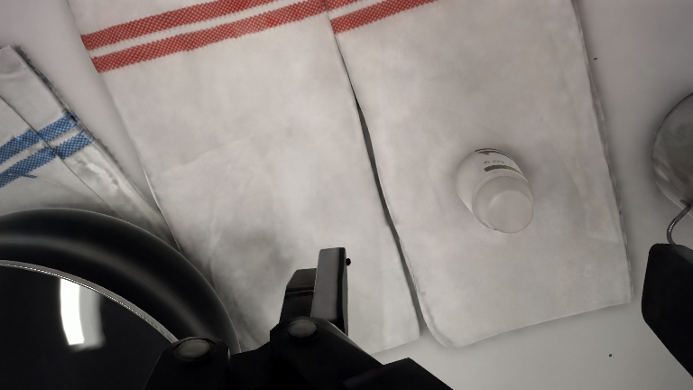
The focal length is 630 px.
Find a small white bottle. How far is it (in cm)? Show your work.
Pixel: (490, 180)
Opposite edges: (471, 211), (520, 171)
Apparent size = sqrt((520 - 471)**2 + (211 - 171)**2) = 63 px
Actual size ~ 3.8 cm
Depth = focal length * actual size / apparent size = 630 * 3.8 / 63 = 38.0 cm
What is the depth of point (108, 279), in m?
0.348
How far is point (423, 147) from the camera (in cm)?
41.0
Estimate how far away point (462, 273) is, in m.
0.446
